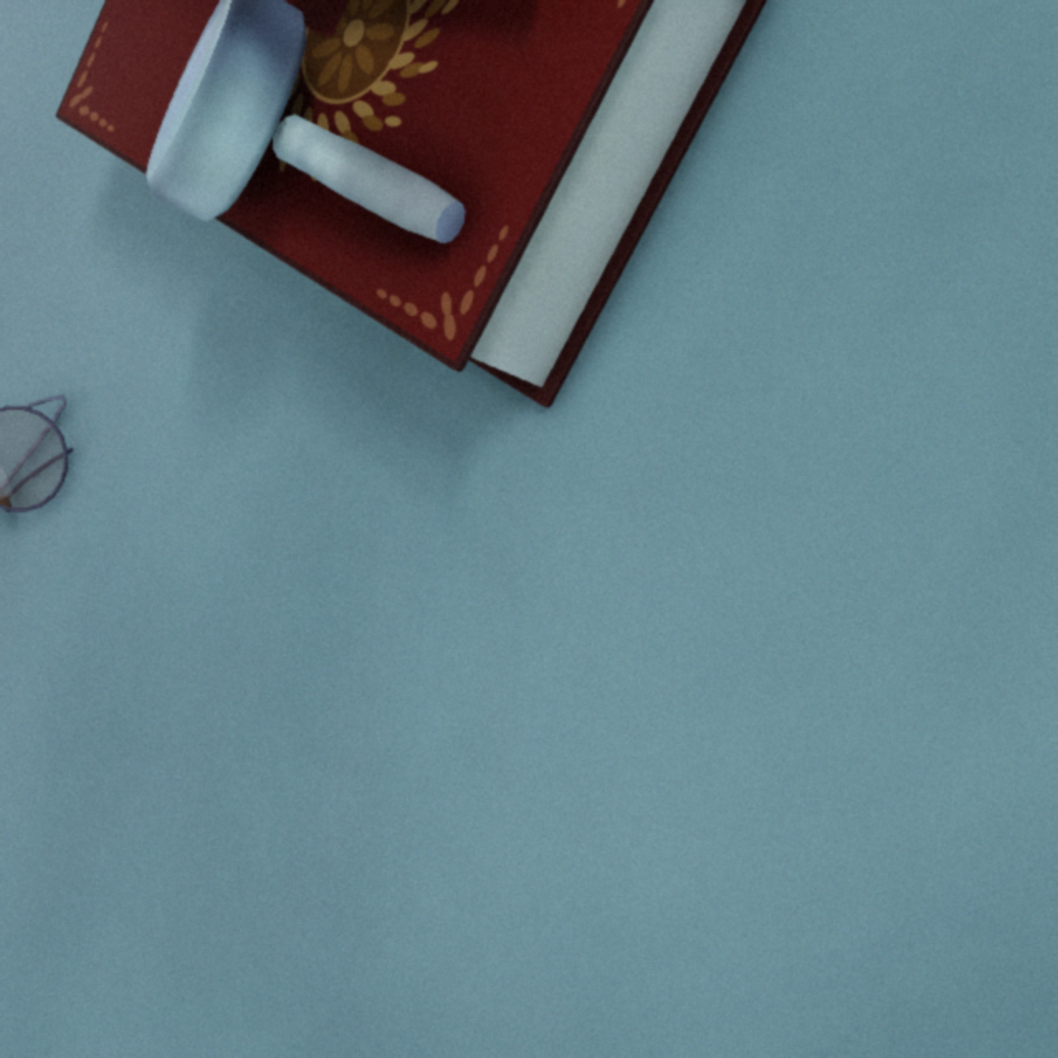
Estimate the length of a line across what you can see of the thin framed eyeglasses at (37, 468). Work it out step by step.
True size ≈ 5.1 cm
Endpoints: (37, 400), (37, 508)
Apparent size = 508 − 400 = 108 px
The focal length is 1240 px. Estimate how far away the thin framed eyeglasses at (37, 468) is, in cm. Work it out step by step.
Distance = focal length × true size ÷ apparent size = 1240 × 5.1 ÷ 108 = 58.6 cm
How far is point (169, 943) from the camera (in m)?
0.492
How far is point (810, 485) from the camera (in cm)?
36.3
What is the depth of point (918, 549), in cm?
34.2
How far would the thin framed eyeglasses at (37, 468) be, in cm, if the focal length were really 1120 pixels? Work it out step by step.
Distance = focal length × true size ÷ apparent size = 1120 × 5.1 ÷ 108 = 52.9 cm
